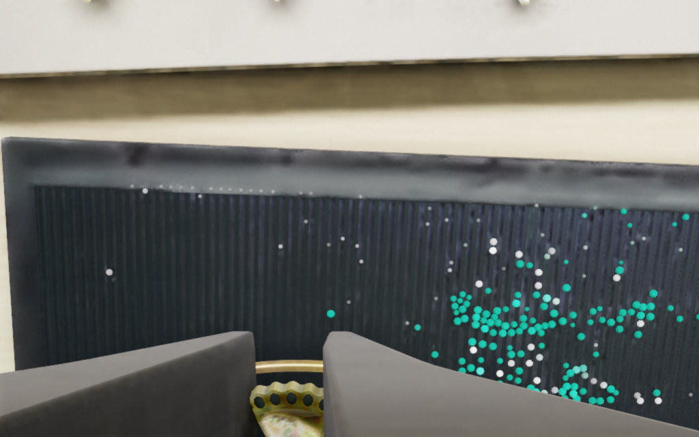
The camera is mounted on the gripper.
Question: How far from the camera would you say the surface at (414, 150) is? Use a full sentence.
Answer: The surface at (414, 150) is at a depth of 9.8 centimetres.

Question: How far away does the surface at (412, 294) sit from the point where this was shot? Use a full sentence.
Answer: Relative to the camera, the surface at (412, 294) sits at a depth of 10.0 centimetres.

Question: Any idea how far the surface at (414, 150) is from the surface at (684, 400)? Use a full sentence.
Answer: The vector from the surface at (414, 150) to the surface at (684, 400) has a length of 5.9 centimetres.

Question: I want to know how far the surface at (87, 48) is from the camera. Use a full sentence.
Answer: In this image, the depth of the surface at (87, 48) is roughly 8.4 centimetres.

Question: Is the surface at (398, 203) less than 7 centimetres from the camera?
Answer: No

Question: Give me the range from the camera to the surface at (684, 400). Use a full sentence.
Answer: From the lens, the surface at (684, 400) is about 10.3 centimetres away.

